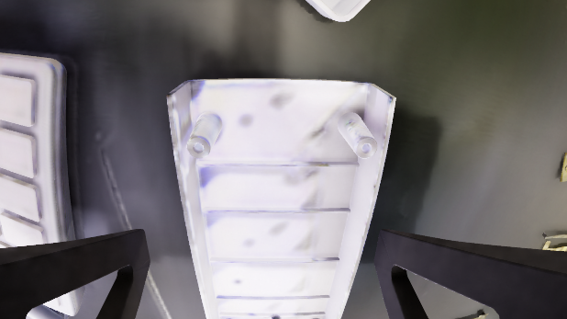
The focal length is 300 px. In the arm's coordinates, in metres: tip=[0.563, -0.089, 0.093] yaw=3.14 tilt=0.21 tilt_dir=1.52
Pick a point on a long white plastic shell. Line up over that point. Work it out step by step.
Long white plastic shell: at (252, 146)
Where the gripper would land: (262, 221)
Offset right in the image ≈ -0.003 m
Offset up in the image ≈ 0.030 m
Image right, in the arm's axes = (cos(yaw), sin(yaw)) = (cos(3.14), sin(3.14)) = (-1.000, 0.002)
Image up, in the arm's axes = (-sin(yaw), cos(yaw)) = (-0.002, -1.000)
Move = offset right · image right + offset up · image up = -0.003 · (-1.000, 0.002) + 0.030 · (-0.002, -1.000) = (0.003, -0.030) m
Target = tip + move = (0.563, -0.089) + (0.003, -0.030) = (0.566, -0.119) m
Length of the move = √(0.003² + (-0.030)²) = 0.030 m
Already lined up (within 0.02 m)? 0.030 ≥ 0.02, so no
